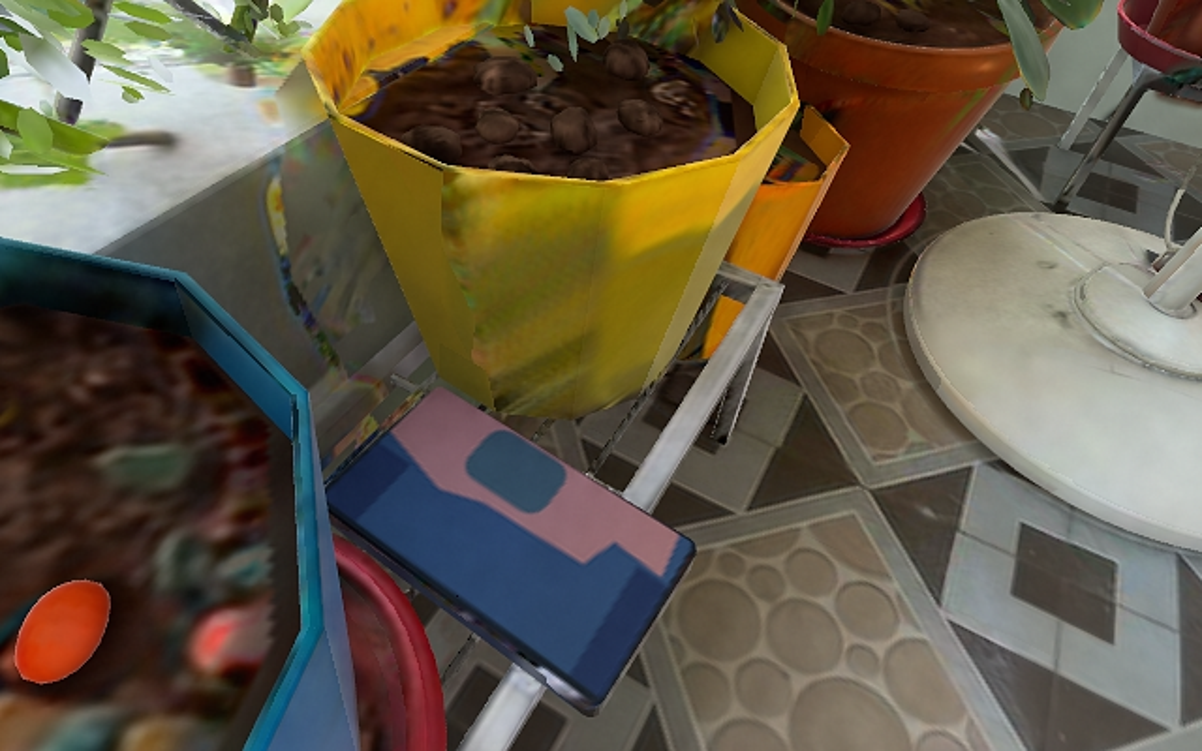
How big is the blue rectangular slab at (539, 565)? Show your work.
Physical size ≈ 15.3 cm
Endpoints: (360, 453), (649, 634)
Size in pixels = √((649 - 360)² + (634 - 453)²) = 341 px
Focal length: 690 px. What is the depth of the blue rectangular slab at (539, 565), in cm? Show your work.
Depth = focal length × physical size / size in pixels = 690 × 15.3 / 341 = 31.0 cm
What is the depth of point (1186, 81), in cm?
69.0
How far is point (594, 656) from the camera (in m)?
0.267
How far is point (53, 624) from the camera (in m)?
0.124
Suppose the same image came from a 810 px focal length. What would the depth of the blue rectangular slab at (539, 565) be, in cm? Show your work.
Depth = focal length × physical size / size in pixels = 810 × 15.3 / 341 = 36.3 cm
